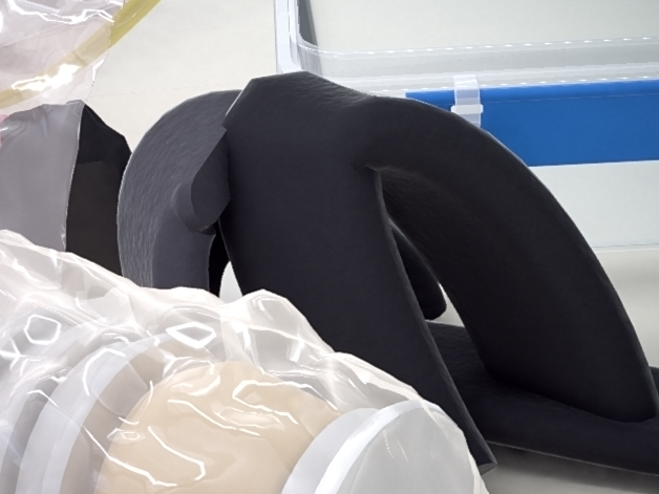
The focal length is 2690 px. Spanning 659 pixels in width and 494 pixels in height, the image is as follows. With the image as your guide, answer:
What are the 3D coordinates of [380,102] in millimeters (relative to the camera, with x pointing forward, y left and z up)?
(561, -11, 30)

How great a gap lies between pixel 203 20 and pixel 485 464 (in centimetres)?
29.3

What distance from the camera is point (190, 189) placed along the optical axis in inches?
22.10

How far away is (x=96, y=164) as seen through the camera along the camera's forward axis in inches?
25.26

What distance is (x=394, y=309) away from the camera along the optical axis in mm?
561

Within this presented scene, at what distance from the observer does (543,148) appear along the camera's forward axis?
2.118ft

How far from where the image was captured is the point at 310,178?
0.562 meters

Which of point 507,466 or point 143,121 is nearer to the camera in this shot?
point 507,466

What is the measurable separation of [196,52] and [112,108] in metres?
0.043

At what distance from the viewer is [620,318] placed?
582mm

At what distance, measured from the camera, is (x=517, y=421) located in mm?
588

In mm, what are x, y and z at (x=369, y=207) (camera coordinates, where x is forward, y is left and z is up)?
(561, -8, 8)

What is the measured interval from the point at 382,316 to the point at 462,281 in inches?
1.44

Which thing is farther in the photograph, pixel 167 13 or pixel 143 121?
pixel 167 13

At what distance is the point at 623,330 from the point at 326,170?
7.6cm

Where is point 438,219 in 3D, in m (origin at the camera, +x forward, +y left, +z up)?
(0.581, -0.024, 0.006)

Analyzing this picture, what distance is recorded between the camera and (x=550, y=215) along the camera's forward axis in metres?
0.573

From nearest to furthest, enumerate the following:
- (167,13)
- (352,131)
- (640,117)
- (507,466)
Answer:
(352,131) < (507,466) < (640,117) < (167,13)

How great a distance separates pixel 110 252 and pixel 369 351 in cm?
11.2

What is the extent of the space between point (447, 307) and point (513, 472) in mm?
76

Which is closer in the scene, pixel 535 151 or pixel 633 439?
pixel 633 439

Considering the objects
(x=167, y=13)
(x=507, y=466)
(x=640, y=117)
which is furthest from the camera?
(x=167, y=13)

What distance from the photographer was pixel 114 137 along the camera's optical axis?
644mm
